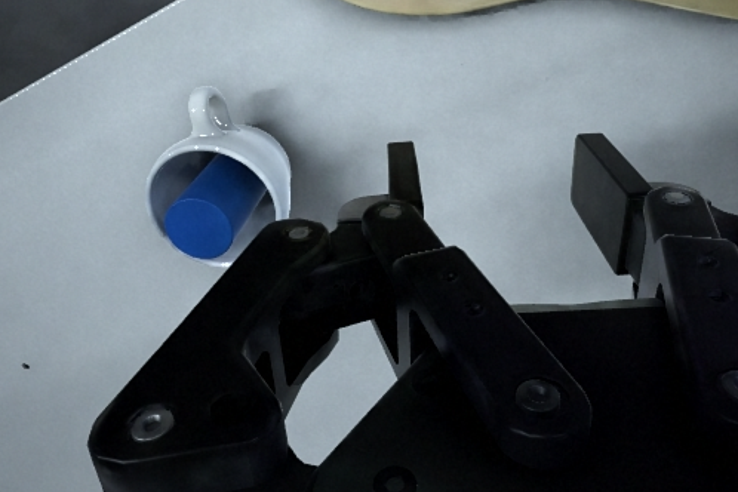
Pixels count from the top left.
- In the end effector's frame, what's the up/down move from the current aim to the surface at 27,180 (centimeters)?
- 7.5 cm down
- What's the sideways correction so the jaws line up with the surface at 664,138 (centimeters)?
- 10.0 cm to the right
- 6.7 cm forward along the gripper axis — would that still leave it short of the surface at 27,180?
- yep
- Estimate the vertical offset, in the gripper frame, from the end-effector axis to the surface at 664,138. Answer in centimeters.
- 3.5 cm down
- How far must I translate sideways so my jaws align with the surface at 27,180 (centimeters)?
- 22.1 cm to the left
